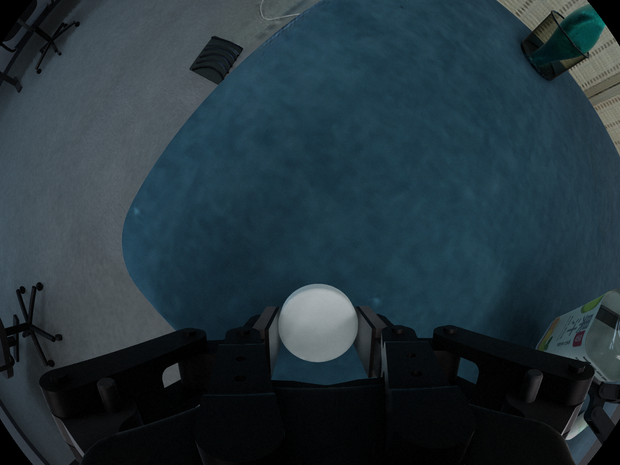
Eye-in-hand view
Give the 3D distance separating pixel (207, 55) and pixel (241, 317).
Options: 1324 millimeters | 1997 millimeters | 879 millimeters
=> 1324 millimeters
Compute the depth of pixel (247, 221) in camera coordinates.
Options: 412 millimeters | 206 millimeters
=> 206 millimeters
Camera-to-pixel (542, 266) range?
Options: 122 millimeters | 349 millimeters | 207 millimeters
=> 207 millimeters
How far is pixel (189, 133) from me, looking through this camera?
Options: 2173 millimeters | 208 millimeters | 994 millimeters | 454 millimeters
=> 208 millimeters
